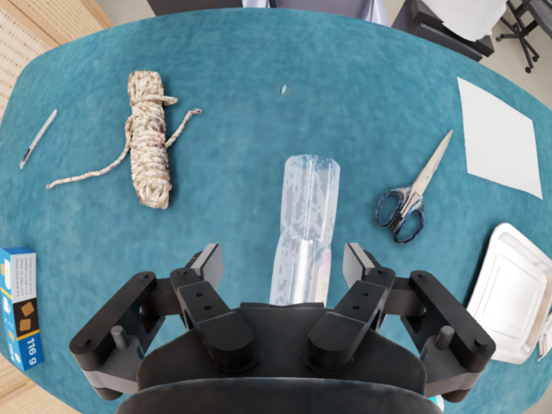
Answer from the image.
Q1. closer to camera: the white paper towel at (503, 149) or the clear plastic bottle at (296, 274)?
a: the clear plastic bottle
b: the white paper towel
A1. a

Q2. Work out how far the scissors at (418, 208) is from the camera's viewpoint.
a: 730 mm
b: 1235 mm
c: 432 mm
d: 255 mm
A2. d

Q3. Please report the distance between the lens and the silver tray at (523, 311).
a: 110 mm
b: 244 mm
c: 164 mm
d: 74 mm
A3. b

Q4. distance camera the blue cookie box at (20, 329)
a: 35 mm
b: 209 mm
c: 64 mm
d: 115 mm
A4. b

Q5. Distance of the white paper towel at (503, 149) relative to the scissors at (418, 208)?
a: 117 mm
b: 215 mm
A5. b

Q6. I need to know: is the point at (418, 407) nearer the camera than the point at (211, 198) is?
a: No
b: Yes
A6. b

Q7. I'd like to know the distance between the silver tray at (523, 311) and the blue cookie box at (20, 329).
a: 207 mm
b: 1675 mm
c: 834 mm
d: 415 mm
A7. c

